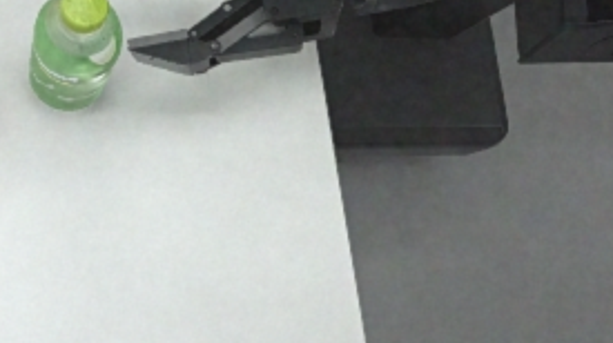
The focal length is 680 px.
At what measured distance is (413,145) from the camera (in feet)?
4.522

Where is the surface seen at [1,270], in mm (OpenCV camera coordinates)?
(-232, 77, 493)

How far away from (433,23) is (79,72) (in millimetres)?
980

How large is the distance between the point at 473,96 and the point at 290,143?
2.914 feet

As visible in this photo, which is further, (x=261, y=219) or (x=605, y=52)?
(x=261, y=219)

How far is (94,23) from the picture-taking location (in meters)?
0.400

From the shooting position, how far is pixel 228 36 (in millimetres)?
396

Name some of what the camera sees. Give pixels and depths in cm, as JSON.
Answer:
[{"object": "green bottle", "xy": [63, 65], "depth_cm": 42.9}]

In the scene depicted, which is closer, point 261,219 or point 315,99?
point 261,219

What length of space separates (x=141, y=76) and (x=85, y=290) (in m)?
0.183

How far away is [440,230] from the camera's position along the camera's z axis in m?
1.605

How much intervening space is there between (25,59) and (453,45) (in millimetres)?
1052

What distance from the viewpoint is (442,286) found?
1.583 meters

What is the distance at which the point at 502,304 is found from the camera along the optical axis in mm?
1638

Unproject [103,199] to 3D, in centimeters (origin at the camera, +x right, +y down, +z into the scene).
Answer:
(-16.4, 2.3, 53.5)

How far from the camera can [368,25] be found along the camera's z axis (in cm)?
135.8

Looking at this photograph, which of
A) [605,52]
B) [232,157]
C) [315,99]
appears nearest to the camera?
[605,52]

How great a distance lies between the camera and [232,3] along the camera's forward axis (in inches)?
15.54
